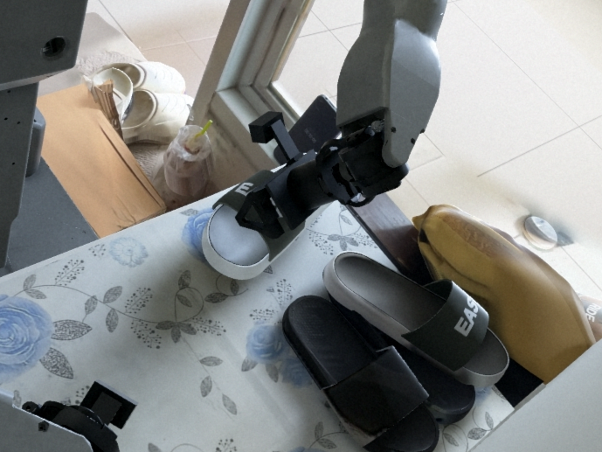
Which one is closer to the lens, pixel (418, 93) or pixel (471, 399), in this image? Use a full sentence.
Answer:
Between pixel (418, 93) and pixel (471, 399), the one that comes first in depth is pixel (418, 93).
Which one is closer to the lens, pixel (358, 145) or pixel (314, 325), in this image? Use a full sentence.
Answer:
Between pixel (358, 145) and pixel (314, 325), the one that comes first in depth is pixel (358, 145).
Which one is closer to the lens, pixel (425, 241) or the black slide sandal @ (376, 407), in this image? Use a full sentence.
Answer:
Between pixel (425, 241) and the black slide sandal @ (376, 407), the one that comes first in depth is the black slide sandal @ (376, 407).
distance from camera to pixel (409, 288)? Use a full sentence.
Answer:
Along the camera's viewing axis, pixel (409, 288) is 1094mm out.
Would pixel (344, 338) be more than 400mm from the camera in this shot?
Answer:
yep
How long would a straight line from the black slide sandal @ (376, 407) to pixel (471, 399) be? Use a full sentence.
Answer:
Pixel (471, 399) lies at a distance from the black slide sandal @ (376, 407) of about 172mm.
